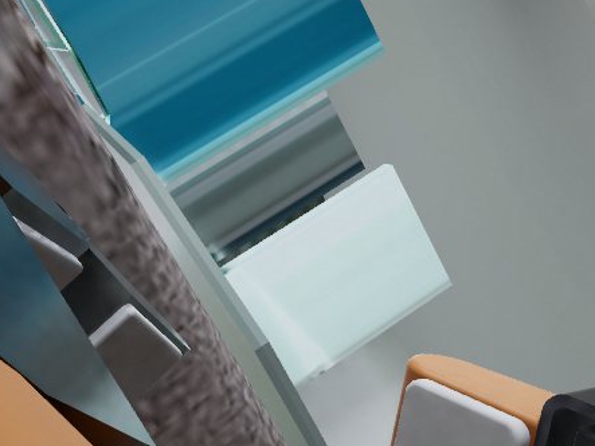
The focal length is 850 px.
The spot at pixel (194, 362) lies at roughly 0.204 m from the camera.
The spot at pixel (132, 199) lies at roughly 0.198 m from the camera.
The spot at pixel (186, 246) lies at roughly 0.173 m from the camera.
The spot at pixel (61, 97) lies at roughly 0.187 m from the camera.
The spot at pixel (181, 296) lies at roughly 0.203 m from the camera.
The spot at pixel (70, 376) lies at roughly 0.036 m from the camera.
